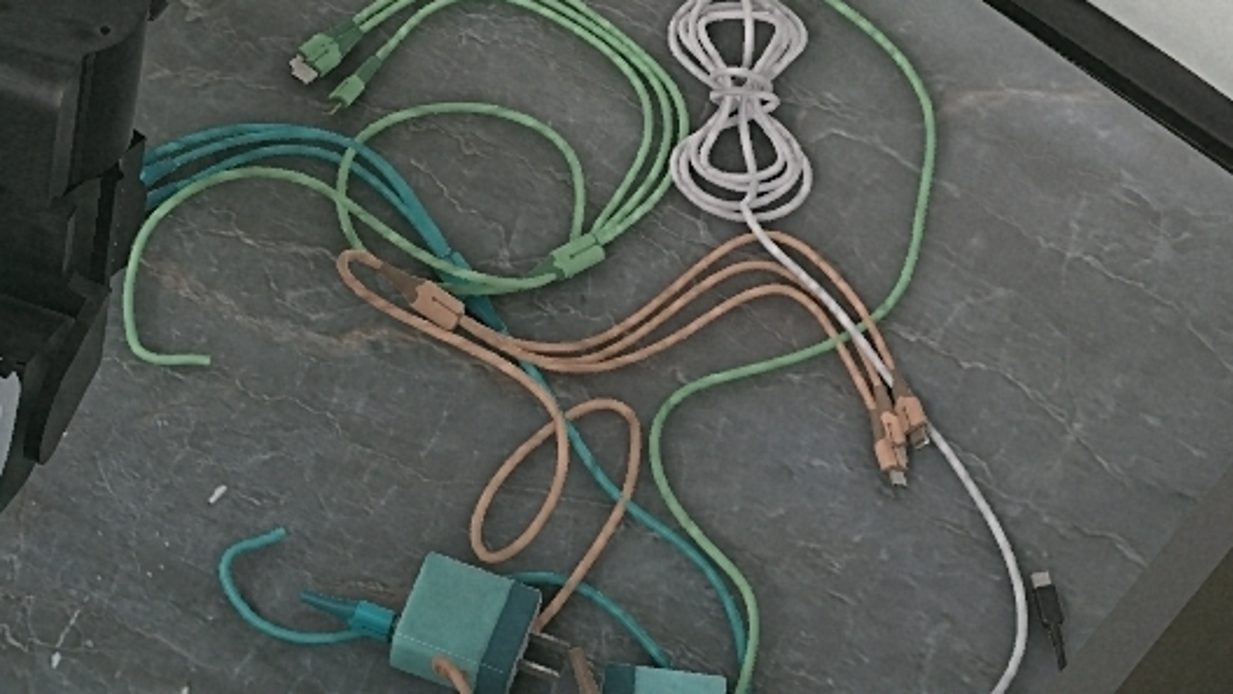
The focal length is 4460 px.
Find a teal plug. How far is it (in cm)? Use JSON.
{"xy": [465, 608], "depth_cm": 163.2}
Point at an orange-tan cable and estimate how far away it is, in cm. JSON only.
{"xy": [421, 297], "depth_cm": 170.6}
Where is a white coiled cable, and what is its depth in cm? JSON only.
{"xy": [739, 96], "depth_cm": 179.3}
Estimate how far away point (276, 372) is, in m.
1.708
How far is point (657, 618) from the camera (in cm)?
167.2
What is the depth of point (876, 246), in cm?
178.1
